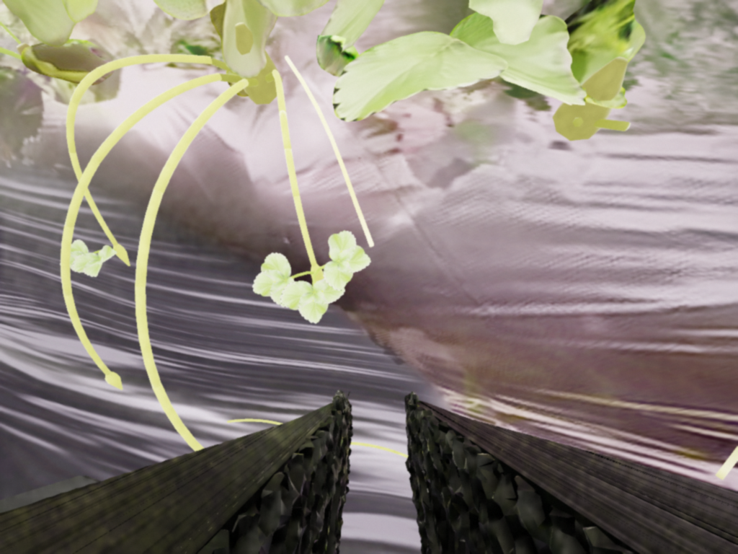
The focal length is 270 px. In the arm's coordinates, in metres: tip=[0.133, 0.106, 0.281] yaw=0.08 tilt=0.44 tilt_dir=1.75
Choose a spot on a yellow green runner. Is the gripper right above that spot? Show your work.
Yellow green runner: at (69, 299)
Where the gripper would land: (380, 389)
Gap right in the image ≈ -0.180 m
Gap up in the image ≈ 0.055 m
Image right, in the arm's axes = (cos(yaw), sin(yaw)) = (cos(0.08), sin(0.08)) = (0.997, 0.080)
Image up, in the arm's axes = (-sin(yaw), cos(yaw)) = (-0.080, 0.997)
Move = gap right × image right + gap up × image up = -0.180 × (0.997, 0.080) + 0.055 × (-0.080, 0.997) = (-0.184, 0.040) m
Target = tip + move = (0.133, 0.106) + (-0.184, 0.040) = (-0.051, 0.146) m
Length of the move = √((-0.184)² + 0.040²) = 0.188 m
Lined up (within 0.02 m)? 0.188 ≥ 0.02, so no
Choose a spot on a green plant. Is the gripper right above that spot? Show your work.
Green plant: at (77, 98)
Where the gripper would land: (380, 389)
Gap right in the image ≈ -0.176 m
Gap up in the image ≈ 0.167 m
Image right, in the arm's axes = (cos(yaw), sin(yaw)) = (cos(0.08), sin(0.08)) = (0.997, 0.080)
Image up, in the arm's axes = (-sin(yaw), cos(yaw)) = (-0.080, 0.997)
Move = gap right × image right + gap up × image up = -0.176 × (0.997, 0.080) + 0.167 × (-0.080, 0.997) = (-0.189, 0.152) m
Target = tip + move = (0.133, 0.106) + (-0.189, 0.152) = (-0.056, 0.258) m
Length of the move = √((-0.189)² + 0.152²) = 0.243 m
Lined up (within 0.02 m)? 0.243 ≥ 0.02, so no
